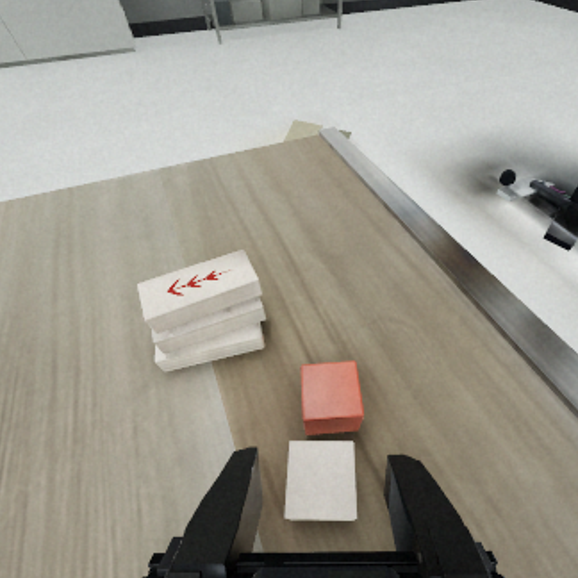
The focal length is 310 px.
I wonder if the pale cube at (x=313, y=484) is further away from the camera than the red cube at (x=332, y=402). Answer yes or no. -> No
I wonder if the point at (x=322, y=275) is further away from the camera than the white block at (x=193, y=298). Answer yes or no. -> Yes
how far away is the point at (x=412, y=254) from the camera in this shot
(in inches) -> 9.3 in
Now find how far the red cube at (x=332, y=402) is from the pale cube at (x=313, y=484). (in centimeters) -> 3.5 cm
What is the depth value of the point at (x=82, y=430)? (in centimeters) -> 17.7 cm
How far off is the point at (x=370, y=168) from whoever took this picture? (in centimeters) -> 30.6 cm
